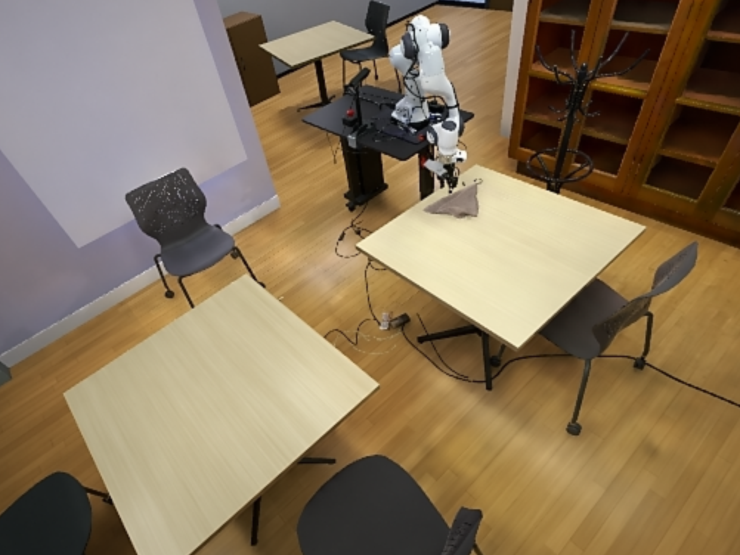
What's the distance between the greyish cloth towel at (455, 202) and the dark chair at (392, 536)?
a. 1.54 m
b. 2.67 m
Answer:
a. 1.54 m
What's the depth to the dark coat rack at (578, 86)?
a. 1.48 m
b. 3.09 m
c. 2.14 m
d. 1.02 m
Answer:
c. 2.14 m
quick check: the dark chair at (392, 536) or the greyish cloth towel at (455, 202) closer to cam?
a. the greyish cloth towel
b. the dark chair
Answer:
b. the dark chair
